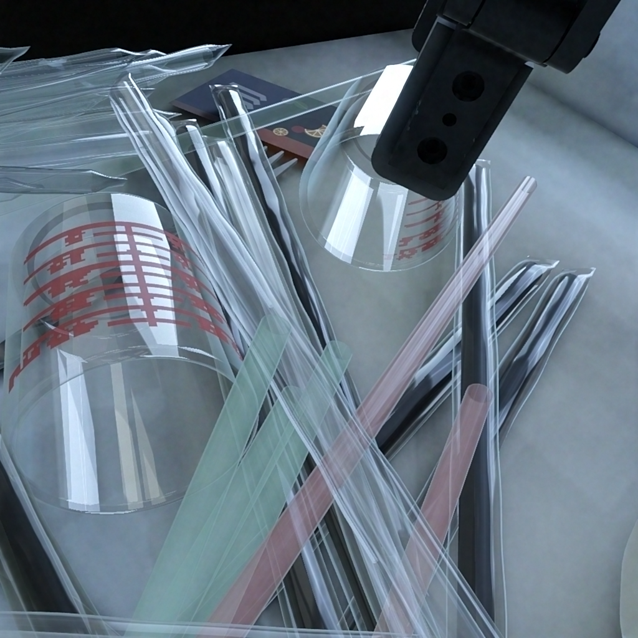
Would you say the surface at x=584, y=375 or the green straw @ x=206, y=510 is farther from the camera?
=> surface at x=584, y=375
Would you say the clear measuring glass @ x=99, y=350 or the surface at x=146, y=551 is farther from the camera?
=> surface at x=146, y=551
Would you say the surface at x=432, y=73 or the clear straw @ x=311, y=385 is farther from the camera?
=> surface at x=432, y=73
